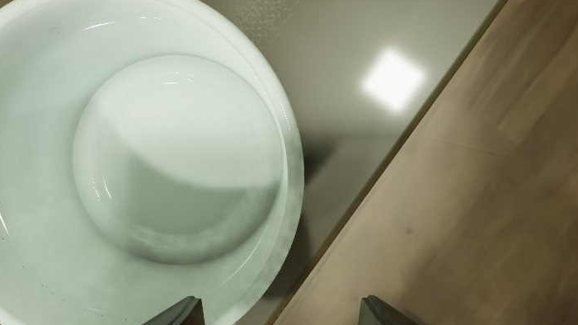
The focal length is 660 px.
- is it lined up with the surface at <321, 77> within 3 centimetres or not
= Yes
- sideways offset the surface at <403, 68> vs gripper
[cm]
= right 3.9
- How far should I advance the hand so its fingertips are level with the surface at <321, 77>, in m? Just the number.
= 0.106
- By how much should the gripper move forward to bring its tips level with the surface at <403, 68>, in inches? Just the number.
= 4.2
